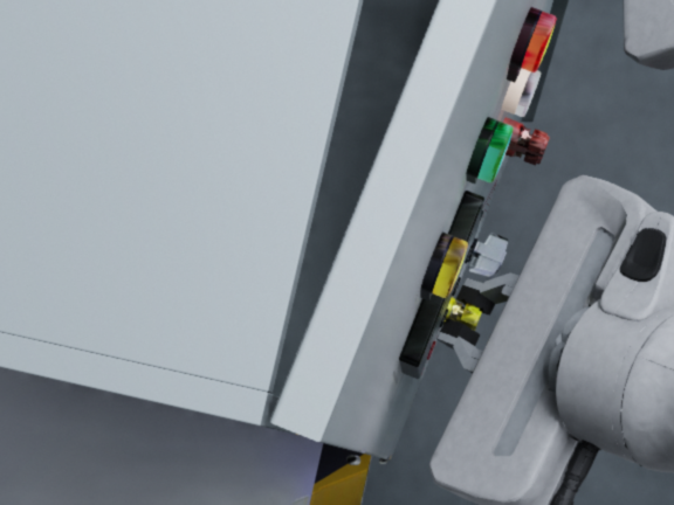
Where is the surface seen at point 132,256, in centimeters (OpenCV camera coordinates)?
(-6.6, 0.1, 46.8)

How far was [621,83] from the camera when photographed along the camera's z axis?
7.337ft

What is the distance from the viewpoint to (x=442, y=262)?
0.671 meters

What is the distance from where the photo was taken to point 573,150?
7.302 ft

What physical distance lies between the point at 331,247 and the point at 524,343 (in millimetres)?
499

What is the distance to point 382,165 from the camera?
46.7 centimetres

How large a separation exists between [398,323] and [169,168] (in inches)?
6.90

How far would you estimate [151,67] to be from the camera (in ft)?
1.564

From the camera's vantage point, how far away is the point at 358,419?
23.55 inches

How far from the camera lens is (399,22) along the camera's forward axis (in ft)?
4.364

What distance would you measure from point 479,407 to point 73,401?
58.5 centimetres

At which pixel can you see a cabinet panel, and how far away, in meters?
[462, 103], 0.497 meters

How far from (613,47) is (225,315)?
1874 mm

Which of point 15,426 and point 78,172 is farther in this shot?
point 15,426

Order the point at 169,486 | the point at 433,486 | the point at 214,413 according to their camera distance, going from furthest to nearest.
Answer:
the point at 433,486 → the point at 169,486 → the point at 214,413

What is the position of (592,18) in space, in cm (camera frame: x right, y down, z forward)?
(40.0, -36.7, 225.4)

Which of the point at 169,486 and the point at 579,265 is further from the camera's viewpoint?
the point at 169,486

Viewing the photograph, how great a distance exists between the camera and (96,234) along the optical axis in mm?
470
